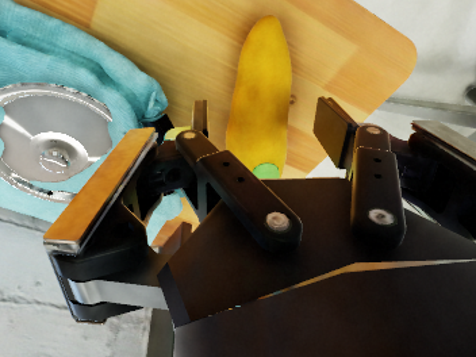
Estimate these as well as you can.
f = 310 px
In gripper coordinates, the offset from the fingertips to the spot at [84, 88] is 0.097 meters left, 0.011 meters up and 0.006 meters forward.
In the tool frame, the up-or-down offset from the tool line to the pot lid is 0.022 meters down.
The horizontal offset in the image from the tool tip to the pot lid is 0.127 meters left.
The along-axis distance from the fingertips to the pot lid works out to 0.006 meters.
